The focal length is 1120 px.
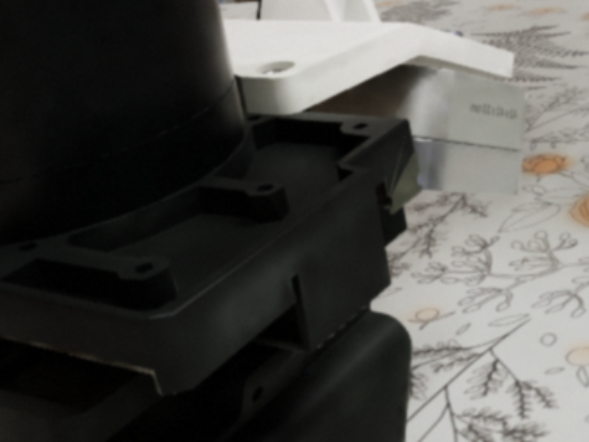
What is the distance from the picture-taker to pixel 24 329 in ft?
0.44

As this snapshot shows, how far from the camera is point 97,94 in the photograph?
141mm

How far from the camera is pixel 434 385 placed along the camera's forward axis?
290 mm

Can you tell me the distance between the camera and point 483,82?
20.8cm

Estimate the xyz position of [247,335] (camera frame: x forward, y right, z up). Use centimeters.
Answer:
(13.0, -0.5, -1.3)

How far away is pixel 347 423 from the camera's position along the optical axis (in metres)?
0.17

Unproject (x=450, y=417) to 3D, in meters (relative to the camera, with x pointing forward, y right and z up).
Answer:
(0.274, 0.039, -0.049)

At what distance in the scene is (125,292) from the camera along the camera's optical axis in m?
0.13

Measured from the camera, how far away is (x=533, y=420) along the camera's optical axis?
265 millimetres

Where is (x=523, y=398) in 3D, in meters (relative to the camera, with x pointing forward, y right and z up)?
(0.274, 0.057, -0.044)

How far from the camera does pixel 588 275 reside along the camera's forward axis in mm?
327

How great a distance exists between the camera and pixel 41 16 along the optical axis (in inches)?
5.32
